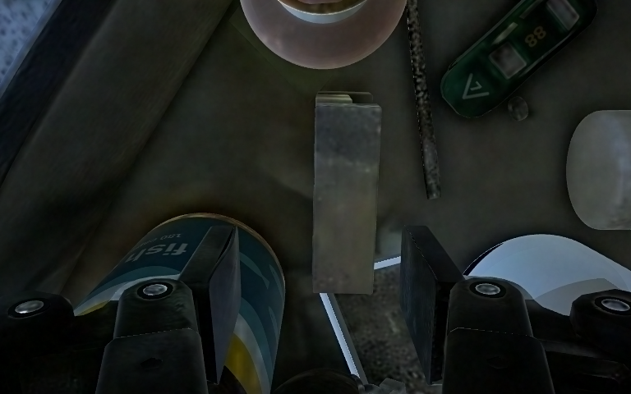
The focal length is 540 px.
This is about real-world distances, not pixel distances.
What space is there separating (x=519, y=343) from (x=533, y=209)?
8.48 inches

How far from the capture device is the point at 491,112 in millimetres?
252

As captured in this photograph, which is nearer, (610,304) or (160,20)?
(610,304)

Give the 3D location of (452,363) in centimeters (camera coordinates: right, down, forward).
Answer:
(1.6, 1.9, 6.2)

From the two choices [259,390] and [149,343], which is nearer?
[149,343]

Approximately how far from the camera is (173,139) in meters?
0.257

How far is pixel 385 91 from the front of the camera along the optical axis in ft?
0.822

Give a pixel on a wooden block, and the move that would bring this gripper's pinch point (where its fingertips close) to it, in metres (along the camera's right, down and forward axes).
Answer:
(342, 172), offset (0.009, -0.025, 0.066)

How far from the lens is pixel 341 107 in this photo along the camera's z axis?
19.9 centimetres

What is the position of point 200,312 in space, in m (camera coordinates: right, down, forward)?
(-0.021, 0.021, 0.100)

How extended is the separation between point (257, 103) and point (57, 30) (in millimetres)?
118

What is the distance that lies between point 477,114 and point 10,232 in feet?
0.636

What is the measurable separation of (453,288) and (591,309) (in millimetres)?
21

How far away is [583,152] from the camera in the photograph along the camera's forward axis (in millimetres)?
238

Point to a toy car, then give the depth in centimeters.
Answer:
(495, 62), 23.4 centimeters

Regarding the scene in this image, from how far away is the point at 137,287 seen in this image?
0.299 feet

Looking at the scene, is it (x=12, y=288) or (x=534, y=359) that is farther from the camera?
(x=12, y=288)

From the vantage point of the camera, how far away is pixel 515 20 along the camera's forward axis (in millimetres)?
229

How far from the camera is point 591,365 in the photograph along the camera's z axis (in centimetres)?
8.2
